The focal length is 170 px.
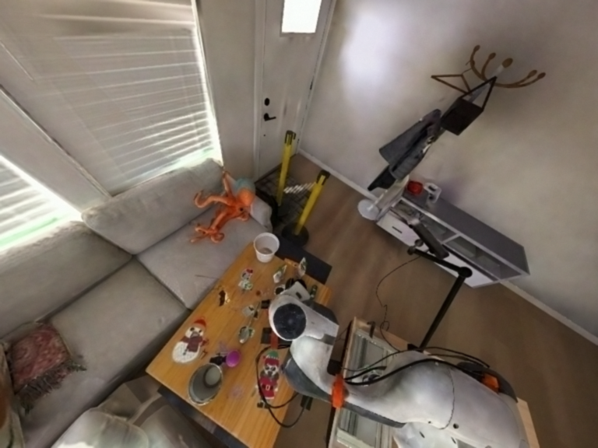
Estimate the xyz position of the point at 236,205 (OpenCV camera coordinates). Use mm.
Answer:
(-526, -154, 1450)

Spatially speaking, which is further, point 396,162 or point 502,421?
point 396,162

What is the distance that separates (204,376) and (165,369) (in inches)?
5.39

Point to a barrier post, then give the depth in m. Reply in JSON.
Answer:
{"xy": [290, 229], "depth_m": 2.094}

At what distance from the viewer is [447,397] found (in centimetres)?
30.6

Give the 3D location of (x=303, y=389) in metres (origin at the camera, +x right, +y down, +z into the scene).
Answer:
(0.009, 0.344, 0.359)

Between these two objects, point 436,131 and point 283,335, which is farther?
point 436,131

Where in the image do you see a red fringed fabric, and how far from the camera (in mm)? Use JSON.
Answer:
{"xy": [34, 359], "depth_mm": 866}

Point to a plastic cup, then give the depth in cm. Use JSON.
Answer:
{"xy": [263, 247], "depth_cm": 94.1}

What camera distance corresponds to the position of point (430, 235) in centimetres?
67.6

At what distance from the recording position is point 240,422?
58.5cm

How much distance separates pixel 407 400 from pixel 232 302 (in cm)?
67.2

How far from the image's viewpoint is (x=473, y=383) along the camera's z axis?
1.066 ft

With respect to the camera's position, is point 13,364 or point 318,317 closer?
point 318,317

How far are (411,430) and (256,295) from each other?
68.0 cm

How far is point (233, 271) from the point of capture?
84.3cm

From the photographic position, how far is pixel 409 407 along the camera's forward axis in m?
0.318

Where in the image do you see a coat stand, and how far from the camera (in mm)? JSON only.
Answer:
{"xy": [459, 120], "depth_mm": 1367}

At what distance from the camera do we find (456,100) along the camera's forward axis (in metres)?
1.318

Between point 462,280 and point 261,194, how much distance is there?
1630 mm

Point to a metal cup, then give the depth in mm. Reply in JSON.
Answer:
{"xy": [198, 393], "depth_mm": 549}

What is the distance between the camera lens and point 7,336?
0.877 meters
